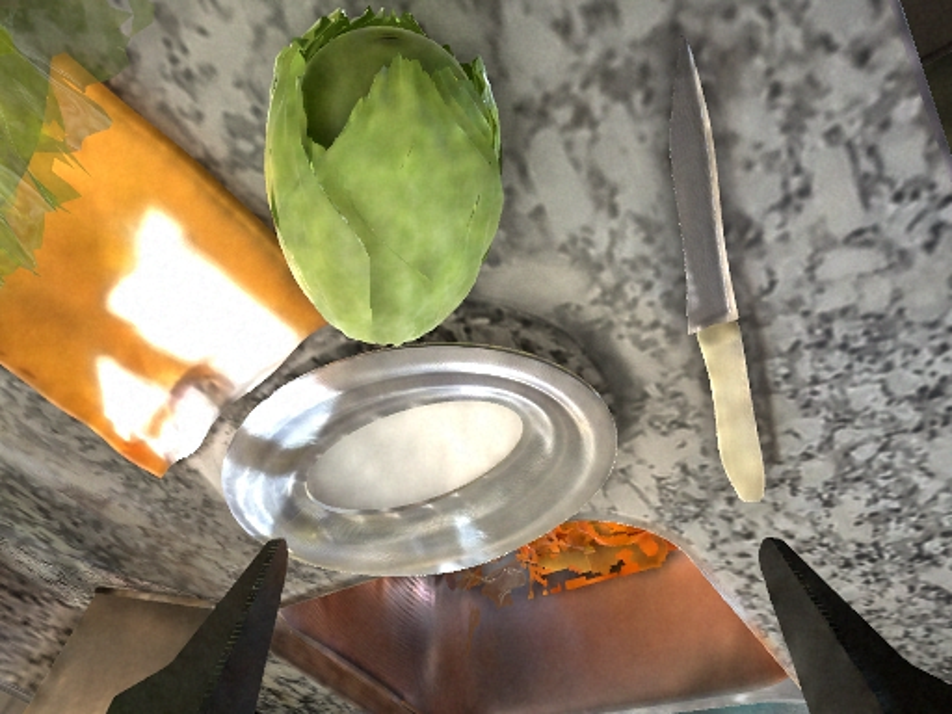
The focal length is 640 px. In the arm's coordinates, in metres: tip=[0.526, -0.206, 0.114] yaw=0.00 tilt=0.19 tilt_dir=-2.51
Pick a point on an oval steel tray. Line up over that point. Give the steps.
Oval steel tray: pixel (417, 499)
Going straight down, the gripper lands at: (560, 211)
Gap right in the image ~ -0.061 m
Gap up in the image ~ -0.170 m
Image right, in the arm's axes = (cos(yaw), sin(yaw)) = (cos(0.00), sin(0.00)) = (1.000, 0.000)
Image up, in the arm's axes = (-sin(yaw), cos(yaw)) = (0.000, 1.000)
Move = gap right * image right + gap up * image up = -0.061 * (1.000, 0.000) + (-0.170) * (0.000, 1.000) = (-0.061, -0.170) m
Goal = tip + move = (0.526, -0.206) + (-0.061, -0.170) = (0.465, -0.376) m
Distance to move = sqrt((-0.061)**2 + (-0.170)**2) = 0.181 m
Lined up already (within 0.02 m)? 0.181 >= 0.02, so no
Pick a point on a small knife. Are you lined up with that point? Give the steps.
Small knife: pixel (696, 145)
Going straight down, the gripper lands at: (560, 211)
Gap right in the image ~ 0.039 m
Gap up in the image ~ 0.028 m
Image right, in the arm's axes = (cos(yaw), sin(yaw)) = (cos(0.00), sin(0.00)) = (1.000, 0.000)
Image up, in the arm's axes = (-sin(yaw), cos(yaw)) = (0.000, 1.000)
Move = gap right * image right + gap up * image up = 0.039 * (1.000, 0.000) + 0.028 * (0.000, 1.000) = (0.039, 0.028) m
Goal = tip + move = (0.526, -0.206) + (0.039, 0.028) = (0.565, -0.178) m
Distance to move = sqrt(0.039**2 + 0.028**2) = 0.048 m
Lined up (within 0.02 m)? 0.048 >= 0.02, so no
